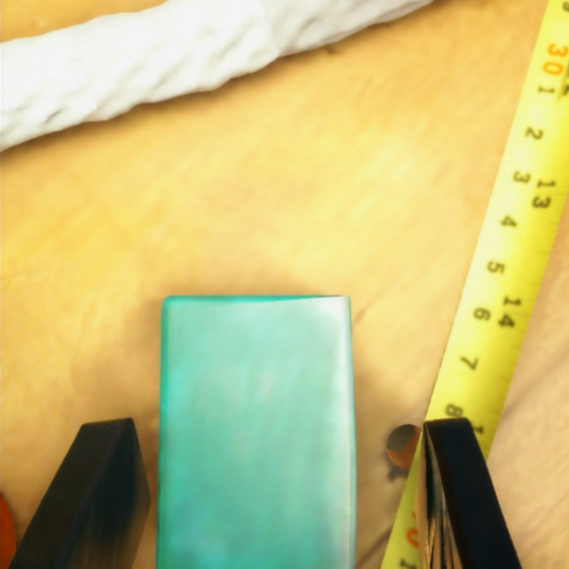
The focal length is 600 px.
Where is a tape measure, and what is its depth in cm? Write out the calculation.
Location: (557, 49)
Edge pixels: (495, 181), (564, 202)
Apparent size = √((564 - 495)² + (202 - 181)²) = 72 px
Real size ≈ 1.5 cm
Depth = focal length × real size / apparent size = 600 × 1.5 / 72 = 12.5 cm
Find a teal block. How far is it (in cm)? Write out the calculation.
Location: (251, 404)
Edge pixels: (159, 431), (355, 431)
Apparent size = 355 - 159 = 196 px
Real size ≈ 2.7 cm
Depth = focal length × real size / apparent size = 600 × 2.7 / 196 = 8.3 cm
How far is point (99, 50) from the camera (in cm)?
11.0
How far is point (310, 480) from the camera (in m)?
0.081
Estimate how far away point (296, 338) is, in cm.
8.3
